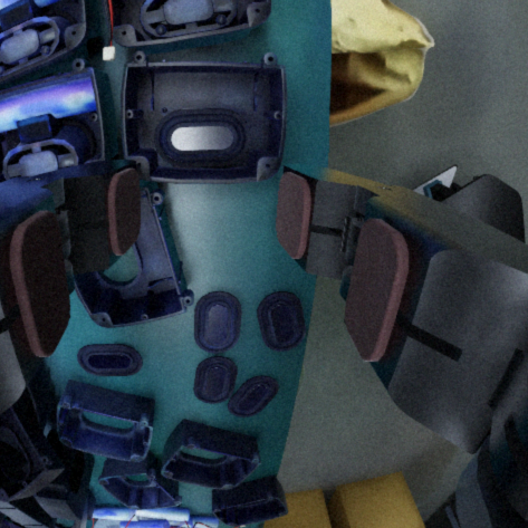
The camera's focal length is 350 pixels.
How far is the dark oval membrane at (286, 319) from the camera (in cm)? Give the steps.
Real span ≈ 3.1 cm
Edges: (260, 326), (303, 315)
Span in the image = √((303 − 260)² + (326 − 315)²) = 44 px
Distance = focal length × real span ÷ span in the image = 350 × 3.1 ÷ 44 = 24.7 cm
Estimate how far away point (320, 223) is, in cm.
11.1
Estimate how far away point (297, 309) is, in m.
0.23
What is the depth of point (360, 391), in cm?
132.0
